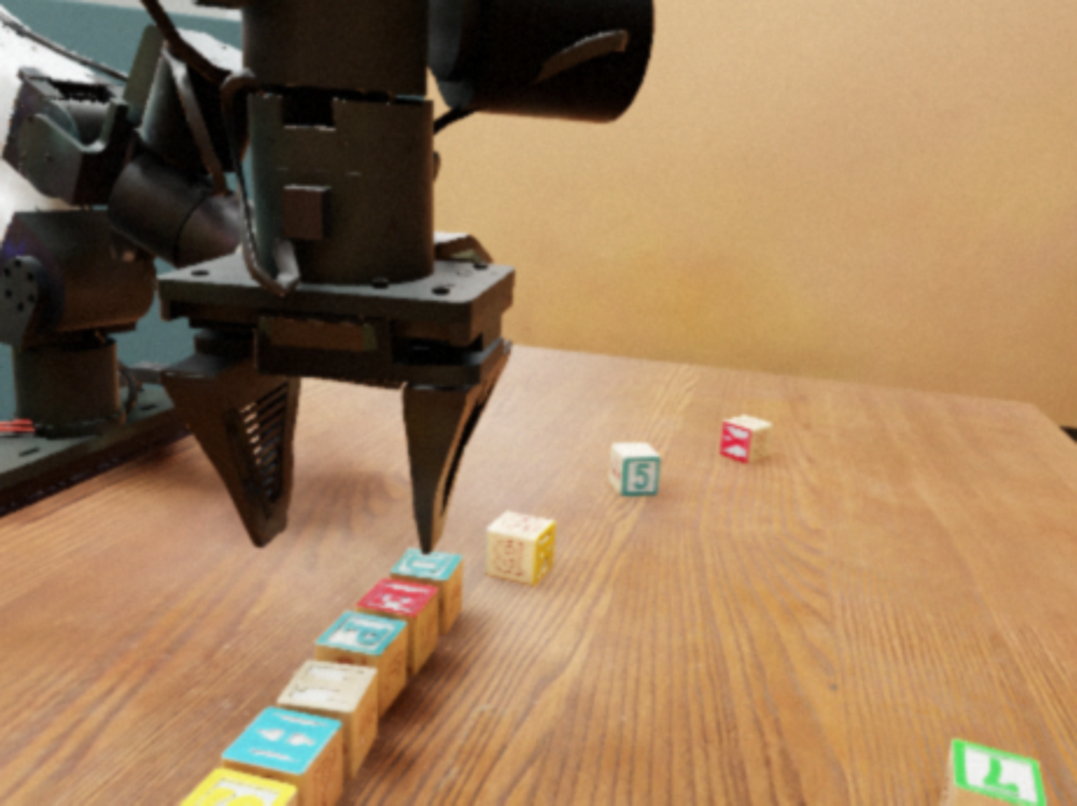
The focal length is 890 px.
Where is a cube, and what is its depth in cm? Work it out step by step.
Position in the image: (402, 597)
Edge pixels: (380, 580), (435, 647)
Size in the image = √((435 - 380)² + (647 - 580)²) = 87 px
True size ≈ 4.1 cm
Depth = focal length · true size / size in the image = 890 · 4.1 / 87 = 41.9 cm
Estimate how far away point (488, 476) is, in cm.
65.8
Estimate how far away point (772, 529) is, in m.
0.59
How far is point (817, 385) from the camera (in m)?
1.02
